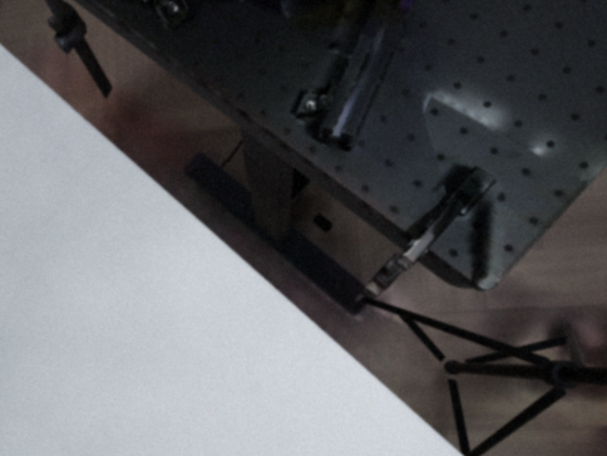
[request] Is the spot at pixel column 361, row 240 less than 2 m from the camera? (Y/N)
[reply] Y
[request] So how far is the spot at pixel column 595, row 145 from the spot at pixel column 522, row 224? (in meters)
[reply] about 0.086 m
[request] Compared with the spot at pixel column 522, row 224, is the spot at pixel column 202, row 191 closer to the camera? (Y/N)
[reply] N
[request] What's the camera depth reading for the spot at pixel column 595, row 145? (in meters)
[reply] about 0.444 m
